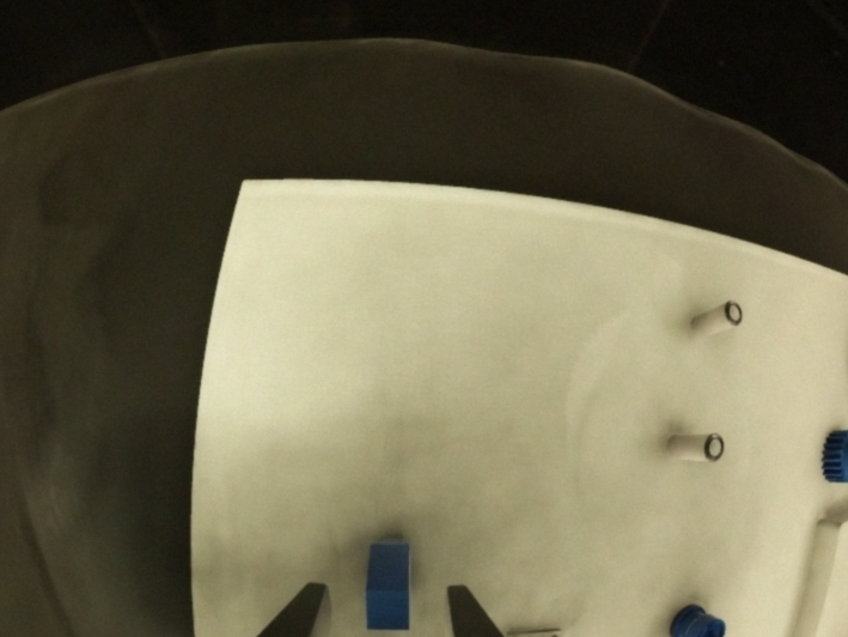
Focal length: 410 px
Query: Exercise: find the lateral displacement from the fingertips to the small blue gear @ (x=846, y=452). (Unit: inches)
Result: 7.0 inches right.
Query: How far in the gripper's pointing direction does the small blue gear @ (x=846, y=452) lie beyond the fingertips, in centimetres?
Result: 1.7 centimetres.
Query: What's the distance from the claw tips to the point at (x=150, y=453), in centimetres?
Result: 8.7 centimetres.
